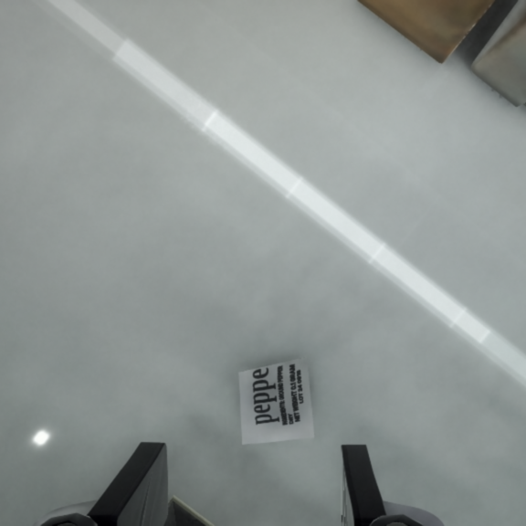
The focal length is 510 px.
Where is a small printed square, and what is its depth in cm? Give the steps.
Location: (268, 402)
Edge pixels: (271, 365), (278, 441)
Span in pixels = √((278 - 271)² + (441 - 365)²) = 76 px
Physical span ≈ 2.8 cm
Depth = focal length · physical span / span in pixels = 510 · 2.8 / 76 = 18.8 cm
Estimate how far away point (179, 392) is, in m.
0.18
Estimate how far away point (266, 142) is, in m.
0.17
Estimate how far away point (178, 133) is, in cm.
17.2
